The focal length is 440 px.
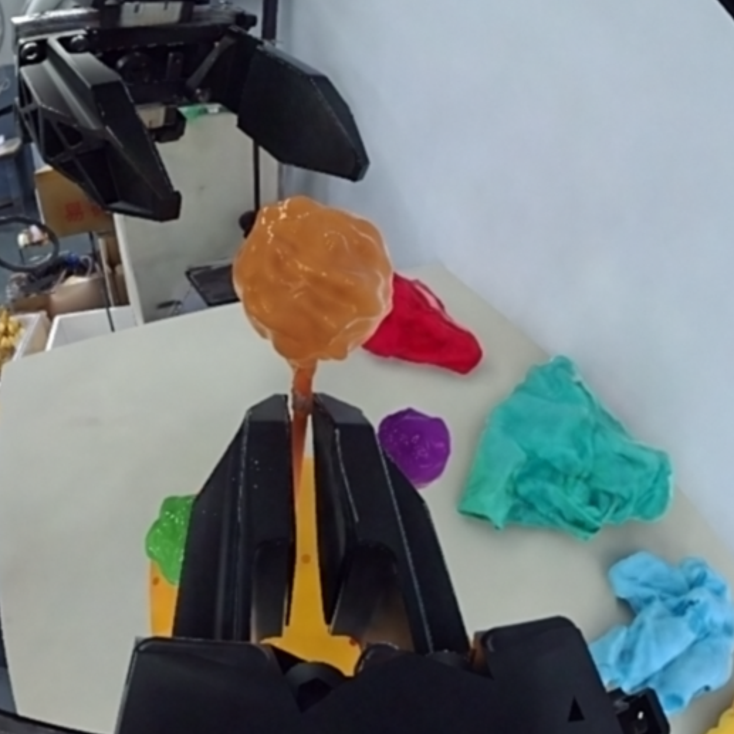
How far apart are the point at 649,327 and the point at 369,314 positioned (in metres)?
0.633

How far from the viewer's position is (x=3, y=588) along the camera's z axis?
0.275 meters

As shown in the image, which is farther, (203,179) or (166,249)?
(166,249)

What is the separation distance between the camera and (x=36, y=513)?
34.5 centimetres

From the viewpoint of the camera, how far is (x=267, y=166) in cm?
104.8

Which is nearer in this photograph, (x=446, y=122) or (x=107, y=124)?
(x=107, y=124)

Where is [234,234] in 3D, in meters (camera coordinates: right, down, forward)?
(-0.370, -0.384, 1.181)

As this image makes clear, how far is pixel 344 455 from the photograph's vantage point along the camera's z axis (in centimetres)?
6.7

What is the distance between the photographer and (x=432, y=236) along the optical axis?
0.891m

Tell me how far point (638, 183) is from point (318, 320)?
63.3cm

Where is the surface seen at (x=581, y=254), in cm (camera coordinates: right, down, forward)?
(33.6, -17.3, 61.4)

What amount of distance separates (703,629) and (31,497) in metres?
0.736

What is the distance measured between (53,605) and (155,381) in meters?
0.313

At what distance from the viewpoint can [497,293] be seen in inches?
30.93

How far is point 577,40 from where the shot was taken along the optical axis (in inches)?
18.74

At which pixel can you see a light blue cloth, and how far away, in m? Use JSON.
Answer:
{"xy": [675, 653], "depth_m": 0.291}

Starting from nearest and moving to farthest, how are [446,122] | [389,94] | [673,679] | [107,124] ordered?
[107,124] < [673,679] < [446,122] < [389,94]

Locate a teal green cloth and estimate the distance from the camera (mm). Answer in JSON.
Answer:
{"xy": [545, 469], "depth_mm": 439}

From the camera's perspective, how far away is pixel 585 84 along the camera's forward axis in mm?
500

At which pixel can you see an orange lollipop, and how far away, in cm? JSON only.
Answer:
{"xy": [325, 280], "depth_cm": 6.1}
